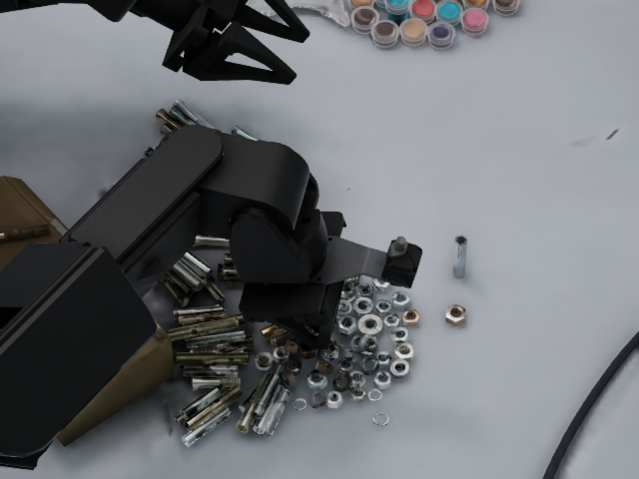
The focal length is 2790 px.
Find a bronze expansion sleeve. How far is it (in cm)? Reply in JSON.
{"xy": [202, 330], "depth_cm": 225.6}
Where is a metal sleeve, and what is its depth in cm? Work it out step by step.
Location: (276, 418)
Edges: (265, 437), (289, 390)
Size in pixels = √((289 − 265)² + (437 − 390)²) = 53 px
True size ≈ 4.4 cm
Distance from the camera = focal length × true size ÷ size in pixels = 2790 × 4.4 ÷ 53 = 231.6 cm
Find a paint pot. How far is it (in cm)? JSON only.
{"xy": [454, 9], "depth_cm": 246.2}
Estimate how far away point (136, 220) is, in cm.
205.1
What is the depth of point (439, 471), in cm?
219.7
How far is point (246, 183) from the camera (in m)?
2.093
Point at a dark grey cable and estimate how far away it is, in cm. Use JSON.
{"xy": [562, 444], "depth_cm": 220.1}
